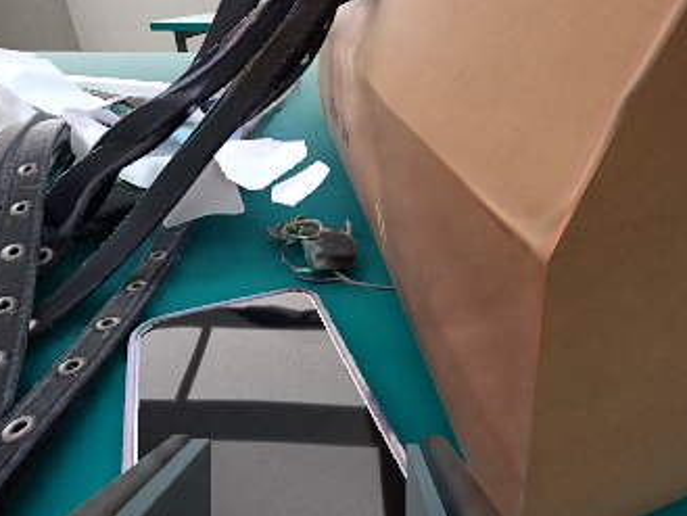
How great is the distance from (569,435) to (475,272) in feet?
0.123

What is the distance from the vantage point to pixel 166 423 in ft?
0.453

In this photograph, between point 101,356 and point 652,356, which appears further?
point 101,356

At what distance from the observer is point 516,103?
74mm

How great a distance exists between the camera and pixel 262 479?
0.122 m

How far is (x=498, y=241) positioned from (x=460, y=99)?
0.040 m

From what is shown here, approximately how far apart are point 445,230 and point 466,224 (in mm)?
18

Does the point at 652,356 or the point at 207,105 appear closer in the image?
the point at 652,356

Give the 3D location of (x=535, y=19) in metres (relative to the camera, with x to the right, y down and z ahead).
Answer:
(0.034, -0.041, 0.075)

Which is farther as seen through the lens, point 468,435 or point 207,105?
point 207,105

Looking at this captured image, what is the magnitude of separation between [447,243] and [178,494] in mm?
80

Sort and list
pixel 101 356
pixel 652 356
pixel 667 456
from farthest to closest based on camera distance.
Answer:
pixel 101 356
pixel 667 456
pixel 652 356

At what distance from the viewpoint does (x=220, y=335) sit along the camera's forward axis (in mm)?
173

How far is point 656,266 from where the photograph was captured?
65 mm

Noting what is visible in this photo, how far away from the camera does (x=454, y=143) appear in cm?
9.4

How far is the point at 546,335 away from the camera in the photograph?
6.6cm

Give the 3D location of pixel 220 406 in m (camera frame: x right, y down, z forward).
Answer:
(-0.041, 0.051, 0.144)

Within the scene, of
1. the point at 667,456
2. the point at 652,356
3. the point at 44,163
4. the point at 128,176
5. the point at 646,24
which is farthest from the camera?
the point at 128,176

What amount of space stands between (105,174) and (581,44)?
222 millimetres

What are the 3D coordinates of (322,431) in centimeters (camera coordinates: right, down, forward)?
(-0.6, 5.6, 13.6)

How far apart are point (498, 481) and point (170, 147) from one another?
25.5 centimetres

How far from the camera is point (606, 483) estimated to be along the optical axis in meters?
0.100

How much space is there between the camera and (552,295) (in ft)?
0.202
